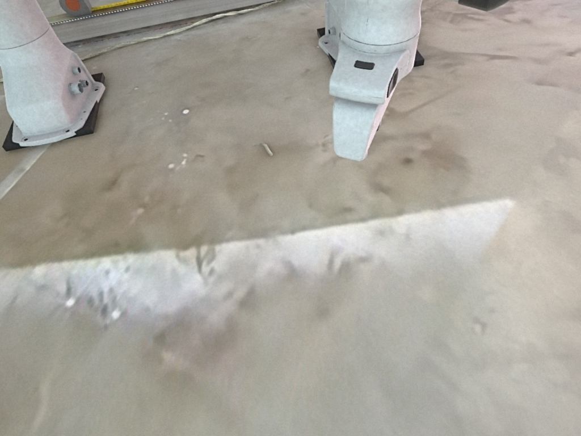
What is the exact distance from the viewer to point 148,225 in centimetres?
62.0

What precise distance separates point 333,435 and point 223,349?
0.156 meters

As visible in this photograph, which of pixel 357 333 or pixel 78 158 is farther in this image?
pixel 78 158

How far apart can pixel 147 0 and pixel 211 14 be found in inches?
6.21

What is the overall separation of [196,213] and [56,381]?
281mm

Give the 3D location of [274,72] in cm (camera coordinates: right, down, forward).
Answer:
(-3.4, -30.4, 84.4)

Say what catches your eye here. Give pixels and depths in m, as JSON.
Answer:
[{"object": "cream twisted cord", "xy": [251, 9], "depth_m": 1.031}, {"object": "yellow measuring tape", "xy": [78, 9], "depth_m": 0.975}]

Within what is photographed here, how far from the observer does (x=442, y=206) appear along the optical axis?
578mm

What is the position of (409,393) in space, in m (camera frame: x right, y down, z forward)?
(0.127, 0.187, 0.429)

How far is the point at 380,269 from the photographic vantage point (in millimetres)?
526

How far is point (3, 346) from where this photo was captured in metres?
0.519

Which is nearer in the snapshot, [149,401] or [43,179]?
[149,401]

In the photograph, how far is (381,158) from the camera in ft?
2.142

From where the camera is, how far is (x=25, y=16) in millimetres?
704

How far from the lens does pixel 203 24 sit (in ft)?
3.350

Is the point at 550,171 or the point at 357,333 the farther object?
the point at 550,171

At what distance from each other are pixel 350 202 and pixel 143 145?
0.403 metres

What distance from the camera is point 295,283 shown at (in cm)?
52.7
